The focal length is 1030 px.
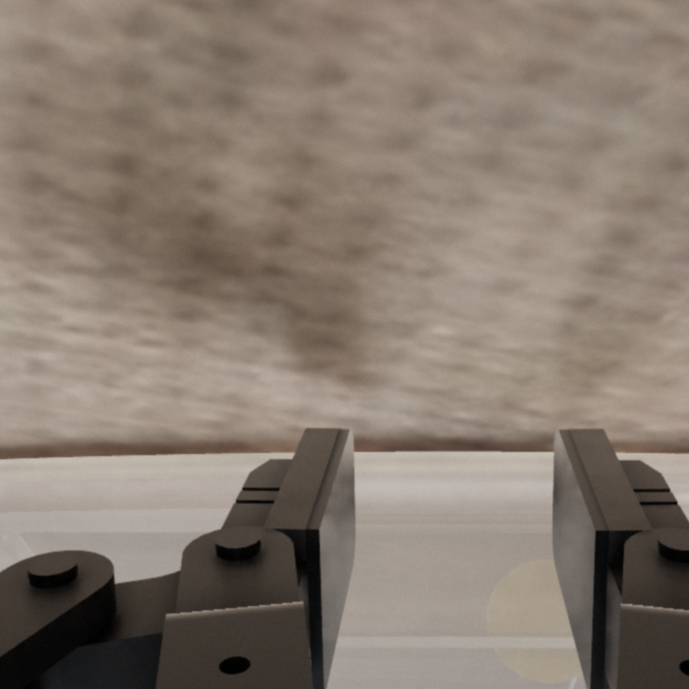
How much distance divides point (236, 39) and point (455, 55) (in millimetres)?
25

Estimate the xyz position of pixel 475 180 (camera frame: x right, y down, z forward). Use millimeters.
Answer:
(17, -22, 135)

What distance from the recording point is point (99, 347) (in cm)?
17.4

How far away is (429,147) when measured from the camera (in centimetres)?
13.1

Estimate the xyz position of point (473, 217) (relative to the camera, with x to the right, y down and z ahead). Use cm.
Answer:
(1.8, -1.7, 14.1)

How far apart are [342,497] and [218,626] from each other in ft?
0.18

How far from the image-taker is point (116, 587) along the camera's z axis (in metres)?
0.12

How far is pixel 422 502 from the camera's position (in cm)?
19.7

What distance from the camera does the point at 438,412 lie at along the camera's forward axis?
0.19 m

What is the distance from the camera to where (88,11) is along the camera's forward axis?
11.7cm

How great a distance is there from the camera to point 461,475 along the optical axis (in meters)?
0.19

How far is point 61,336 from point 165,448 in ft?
0.13

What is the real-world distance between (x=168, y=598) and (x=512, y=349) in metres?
0.07

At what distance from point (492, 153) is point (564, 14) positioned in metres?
0.02

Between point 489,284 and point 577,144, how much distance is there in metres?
0.03

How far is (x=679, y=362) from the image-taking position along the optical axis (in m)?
0.17

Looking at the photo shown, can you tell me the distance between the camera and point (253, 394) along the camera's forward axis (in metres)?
0.18

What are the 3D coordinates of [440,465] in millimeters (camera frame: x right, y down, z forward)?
(18, 22, 190)
